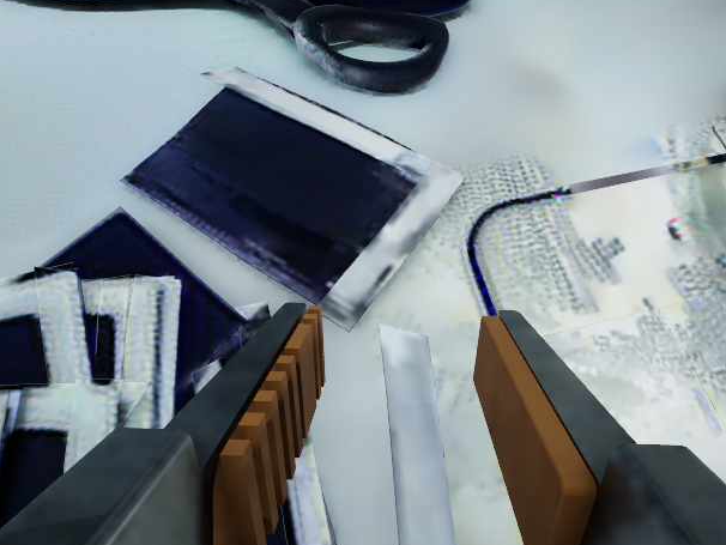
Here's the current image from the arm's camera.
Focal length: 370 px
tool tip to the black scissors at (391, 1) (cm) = 17.0
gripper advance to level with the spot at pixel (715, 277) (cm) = 6.4
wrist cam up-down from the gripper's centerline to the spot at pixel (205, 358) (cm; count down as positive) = 2.4
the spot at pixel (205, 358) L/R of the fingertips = left
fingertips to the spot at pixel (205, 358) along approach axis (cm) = 3.5
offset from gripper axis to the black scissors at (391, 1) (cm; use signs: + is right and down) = [-0.5, -9.4]
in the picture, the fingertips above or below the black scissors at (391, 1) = below
